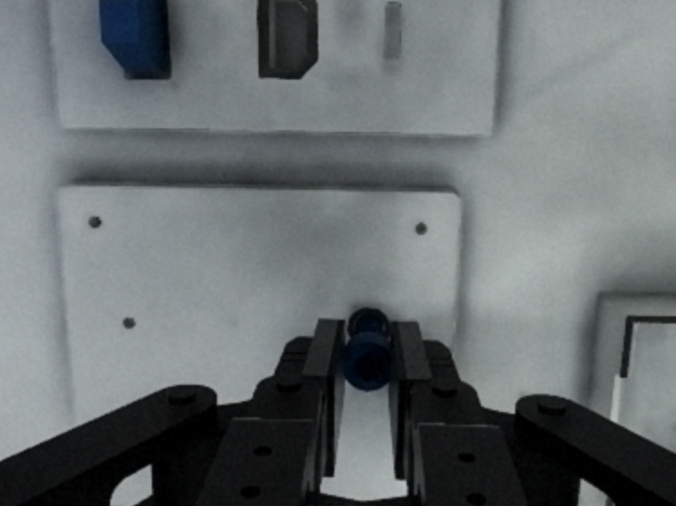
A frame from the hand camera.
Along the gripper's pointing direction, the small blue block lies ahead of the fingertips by 8 millimeters.
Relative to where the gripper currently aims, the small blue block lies 56 millimeters left and 86 millimeters up.
